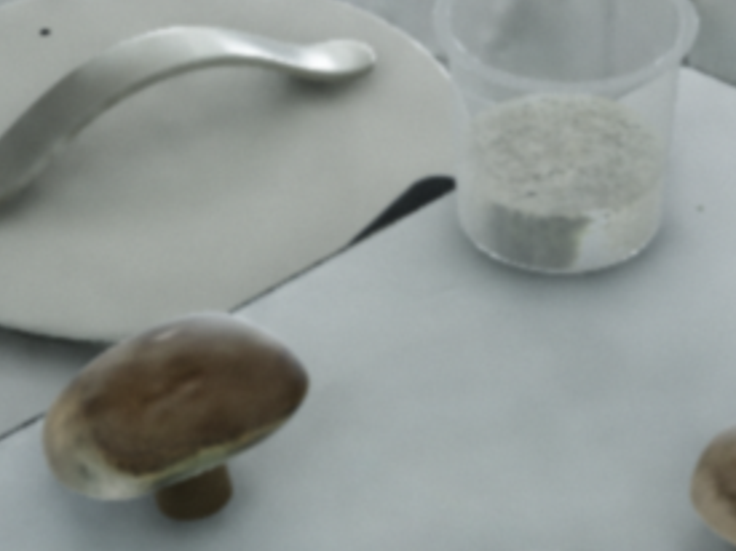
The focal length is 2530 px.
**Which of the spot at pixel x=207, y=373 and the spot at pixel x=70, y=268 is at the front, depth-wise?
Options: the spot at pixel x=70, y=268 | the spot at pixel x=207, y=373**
the spot at pixel x=207, y=373

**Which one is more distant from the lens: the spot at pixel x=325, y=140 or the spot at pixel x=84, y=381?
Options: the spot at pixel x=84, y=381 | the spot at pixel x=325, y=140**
the spot at pixel x=325, y=140

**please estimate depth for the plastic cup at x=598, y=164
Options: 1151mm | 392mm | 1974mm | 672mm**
672mm

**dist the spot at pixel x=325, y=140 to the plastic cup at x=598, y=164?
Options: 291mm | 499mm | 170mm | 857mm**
170mm

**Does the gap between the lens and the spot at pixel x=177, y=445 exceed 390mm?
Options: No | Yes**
Yes

